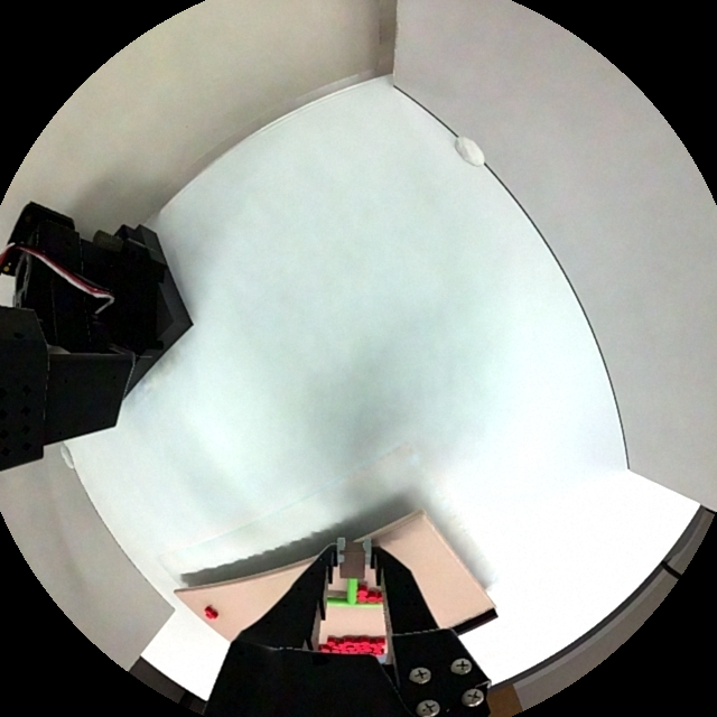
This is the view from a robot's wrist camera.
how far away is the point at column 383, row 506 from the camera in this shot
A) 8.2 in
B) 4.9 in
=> B
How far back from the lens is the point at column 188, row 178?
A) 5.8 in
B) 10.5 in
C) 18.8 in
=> A
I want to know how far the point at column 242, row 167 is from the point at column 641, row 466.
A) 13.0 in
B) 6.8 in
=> A
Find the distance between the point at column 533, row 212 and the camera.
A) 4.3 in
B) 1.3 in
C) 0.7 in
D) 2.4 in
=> A
